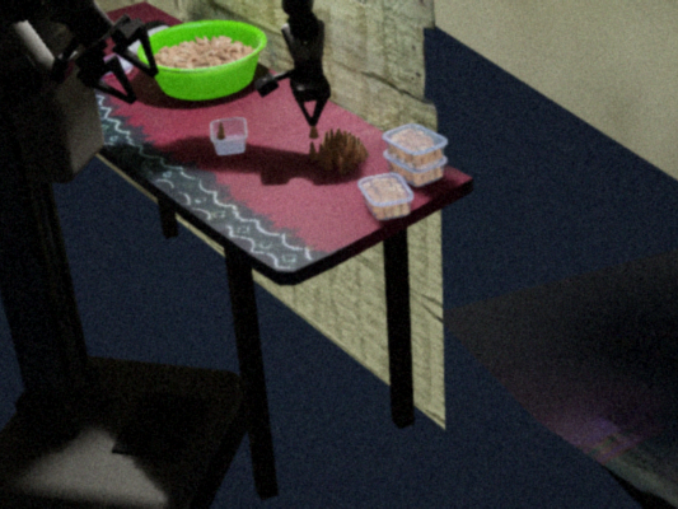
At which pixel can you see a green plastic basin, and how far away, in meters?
(219, 82), 2.679 meters

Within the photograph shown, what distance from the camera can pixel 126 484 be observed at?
2.363m

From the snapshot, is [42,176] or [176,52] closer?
[42,176]

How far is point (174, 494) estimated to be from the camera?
2343mm

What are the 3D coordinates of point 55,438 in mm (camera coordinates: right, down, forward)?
(-601, 389, 2499)

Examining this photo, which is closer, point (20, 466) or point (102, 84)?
point (102, 84)

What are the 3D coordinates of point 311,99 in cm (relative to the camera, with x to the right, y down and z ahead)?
(-5.6, -31.0, 237.2)

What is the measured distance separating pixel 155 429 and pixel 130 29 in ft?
3.305

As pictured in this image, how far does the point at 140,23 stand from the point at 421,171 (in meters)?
0.686

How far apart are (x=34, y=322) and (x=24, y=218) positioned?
0.246 meters

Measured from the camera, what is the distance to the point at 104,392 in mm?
2625

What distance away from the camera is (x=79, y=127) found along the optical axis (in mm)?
2145

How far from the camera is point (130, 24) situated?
5.867 feet

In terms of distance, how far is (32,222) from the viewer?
2253 millimetres

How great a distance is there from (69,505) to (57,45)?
923 mm

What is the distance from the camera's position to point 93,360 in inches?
107.50

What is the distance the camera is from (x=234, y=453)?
262.0 centimetres

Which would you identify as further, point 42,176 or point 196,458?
point 196,458

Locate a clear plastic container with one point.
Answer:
[230,129]

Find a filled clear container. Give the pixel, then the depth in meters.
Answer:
(424, 158), 2.268 meters
